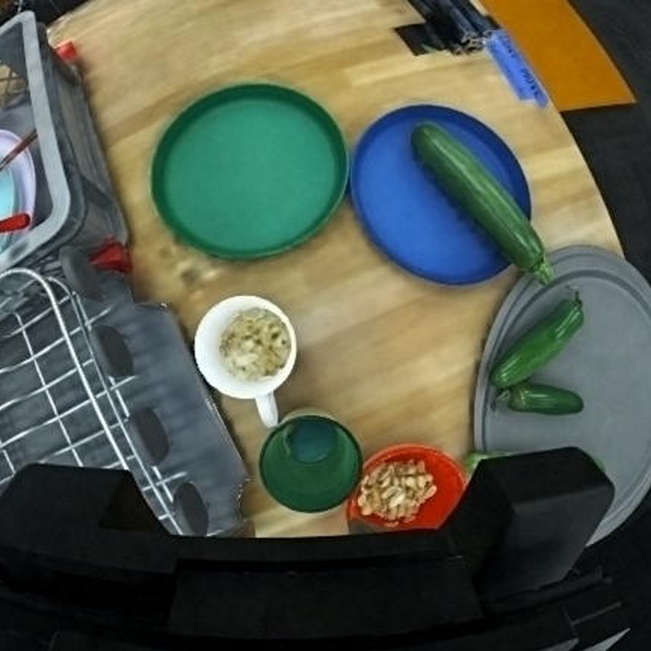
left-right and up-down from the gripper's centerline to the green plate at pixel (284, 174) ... left by 0.4 in and up by 5.4 in
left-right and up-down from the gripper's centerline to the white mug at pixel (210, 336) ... left by 2.6 in and up by 0.5 in
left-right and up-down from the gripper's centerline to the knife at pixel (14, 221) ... left by 11.2 in and up by 4.7 in
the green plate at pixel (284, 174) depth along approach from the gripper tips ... 10.9 in
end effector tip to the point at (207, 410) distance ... 8.1 in
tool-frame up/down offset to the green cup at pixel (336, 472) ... down by 3.8 in
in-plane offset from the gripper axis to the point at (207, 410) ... left by 3.1 in and down by 2.4 in
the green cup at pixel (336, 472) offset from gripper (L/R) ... right by 1.3 in
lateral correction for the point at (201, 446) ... left
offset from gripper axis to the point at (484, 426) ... right by 7.3 in and down by 3.3 in
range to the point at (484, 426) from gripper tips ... 10.7 in
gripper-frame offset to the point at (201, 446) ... left by 3.3 in, down by 3.6 in and forward by 6.6 in
